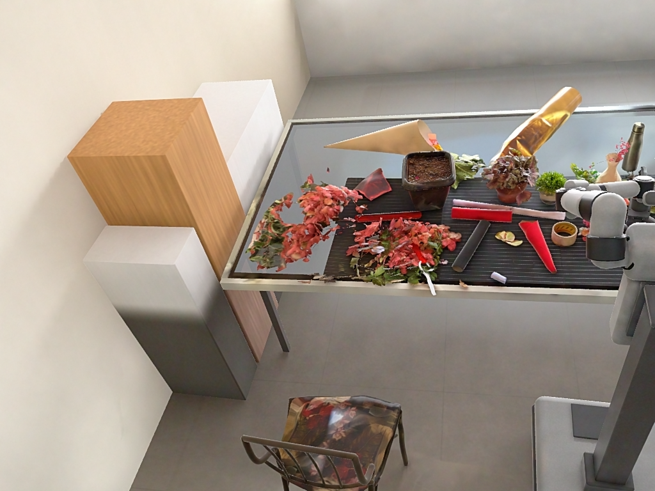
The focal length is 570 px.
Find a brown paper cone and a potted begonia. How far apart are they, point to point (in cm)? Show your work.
Brown paper cone: at (398, 139), depth: about 260.6 cm
Potted begonia: at (520, 173), depth: about 228.5 cm
Offset across the image: about 48.7 cm
Depth offset = 260.6 - 228.5 = 32.1 cm
Distance = sqrt(offset across the image^2 + depth offset^2) = sqrt(48.7^2 + 32.1^2) = 58.3 cm
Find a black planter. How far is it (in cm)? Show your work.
Pixel: (418, 173)
Edge pixels: (427, 151), (430, 209)
Span in the image = sqrt((430 - 427)^2 + (209 - 151)^2) = 58 px
True span: about 24.4 cm
Distance from the camera = focal length * true span / span in the image = 570 * 24.4 / 58 = 239.8 cm
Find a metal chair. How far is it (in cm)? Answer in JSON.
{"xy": [309, 442], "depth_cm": 212.7}
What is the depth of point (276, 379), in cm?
293.3
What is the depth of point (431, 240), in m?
2.258
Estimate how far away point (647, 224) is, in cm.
148.7
